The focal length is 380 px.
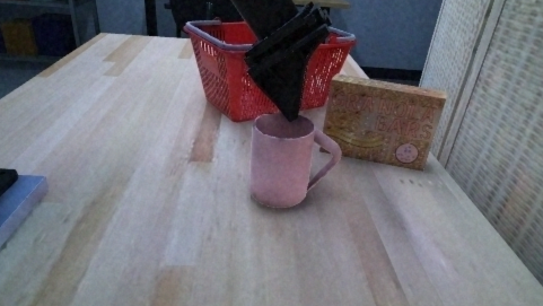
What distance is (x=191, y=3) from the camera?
2.00 m

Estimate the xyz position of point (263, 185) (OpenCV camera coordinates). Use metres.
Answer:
(-0.009, 0.040, 0.459)

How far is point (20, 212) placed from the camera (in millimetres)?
419

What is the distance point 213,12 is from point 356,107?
1.64 meters

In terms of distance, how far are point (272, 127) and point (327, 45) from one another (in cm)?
25.1

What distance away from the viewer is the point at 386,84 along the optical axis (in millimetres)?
559

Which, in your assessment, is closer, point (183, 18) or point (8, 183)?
point (8, 183)

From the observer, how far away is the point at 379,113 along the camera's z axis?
56.1 cm

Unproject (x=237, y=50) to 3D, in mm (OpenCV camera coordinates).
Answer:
(-52, -158, 583)

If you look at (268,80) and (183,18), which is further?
(183,18)

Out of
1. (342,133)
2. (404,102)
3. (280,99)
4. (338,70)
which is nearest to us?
(280,99)

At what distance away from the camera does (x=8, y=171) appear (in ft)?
1.50

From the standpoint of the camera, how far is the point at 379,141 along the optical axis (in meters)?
0.58

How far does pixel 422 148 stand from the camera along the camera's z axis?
565 millimetres

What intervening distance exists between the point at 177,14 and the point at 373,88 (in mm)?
1763

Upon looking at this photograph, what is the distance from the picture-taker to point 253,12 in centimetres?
40.7

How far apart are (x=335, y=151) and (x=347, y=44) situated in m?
0.31
